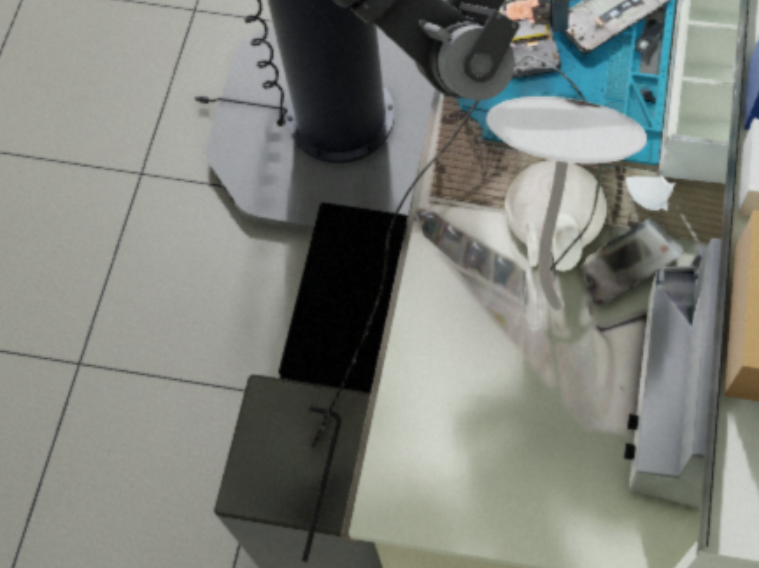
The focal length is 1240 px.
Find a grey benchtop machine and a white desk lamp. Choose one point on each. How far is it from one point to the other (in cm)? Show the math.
Grey benchtop machine: pixel (668, 370), depth ≈ 140.6 cm
White desk lamp: pixel (596, 135), depth ≈ 139.1 cm
Gap across the image ≈ 27.9 cm
Depth gap = 140.6 - 139.1 = 1.5 cm
Distance = √(gap across the image² + depth gap²) = √(27.9² + 1.5²) = 27.9 cm
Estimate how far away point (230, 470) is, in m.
1.719
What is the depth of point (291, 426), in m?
1.748
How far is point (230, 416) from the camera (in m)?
2.230
